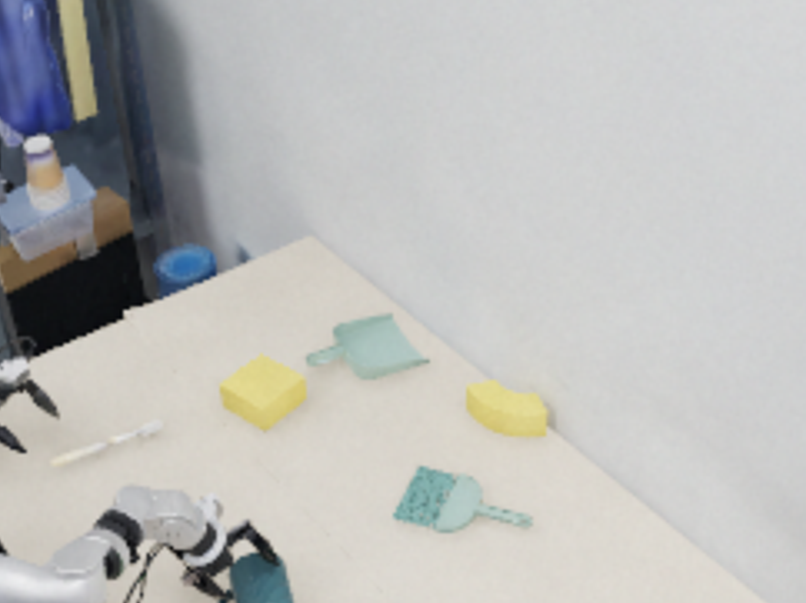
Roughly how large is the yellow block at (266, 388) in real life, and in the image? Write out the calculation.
True size ≈ 11.6 cm
Edges: (235, 412), (292, 369)
Size in the image = sqrt((292 - 235)^2 + (412 - 369)^2) = 71 px
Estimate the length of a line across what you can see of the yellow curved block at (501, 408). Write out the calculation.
True size ≈ 12.4 cm
Edges: (466, 408), (545, 408)
Size in the image = 545 - 466 = 79 px
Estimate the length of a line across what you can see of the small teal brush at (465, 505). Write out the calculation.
True size ≈ 19.3 cm
Edges: (403, 494), (532, 518)
Size in the image = sqrt((532 - 403)^2 + (518 - 494)^2) = 131 px
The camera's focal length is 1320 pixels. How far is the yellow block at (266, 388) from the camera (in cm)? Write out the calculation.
Depth = focal length * true size / size in the image = 1320 * 11.6 / 71 = 215.7 cm
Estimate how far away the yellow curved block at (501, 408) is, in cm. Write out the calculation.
Depth = focal length * true size / size in the image = 1320 * 12.4 / 79 = 207.2 cm
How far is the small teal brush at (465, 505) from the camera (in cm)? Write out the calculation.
Depth = focal length * true size / size in the image = 1320 * 19.3 / 131 = 194.5 cm
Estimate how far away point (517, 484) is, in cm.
197.5
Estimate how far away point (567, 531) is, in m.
1.898
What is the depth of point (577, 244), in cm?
180.5
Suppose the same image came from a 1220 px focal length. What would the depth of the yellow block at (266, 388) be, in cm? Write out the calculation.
Depth = focal length * true size / size in the image = 1220 * 11.6 / 71 = 199.3 cm
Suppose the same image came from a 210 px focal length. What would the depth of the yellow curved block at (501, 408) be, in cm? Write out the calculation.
Depth = focal length * true size / size in the image = 210 * 12.4 / 79 = 33.0 cm
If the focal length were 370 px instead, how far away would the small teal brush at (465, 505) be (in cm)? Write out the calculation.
Depth = focal length * true size / size in the image = 370 * 19.3 / 131 = 54.5 cm
